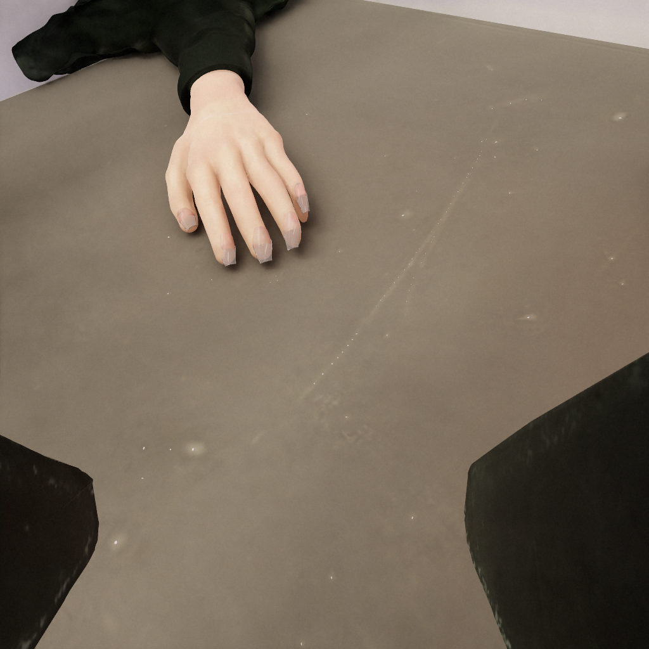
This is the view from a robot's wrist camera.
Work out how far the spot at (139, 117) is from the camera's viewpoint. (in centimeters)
52.8
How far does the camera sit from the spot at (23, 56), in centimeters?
61.1
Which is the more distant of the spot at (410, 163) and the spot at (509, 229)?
spot at (410, 163)
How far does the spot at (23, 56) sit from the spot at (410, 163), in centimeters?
49.1
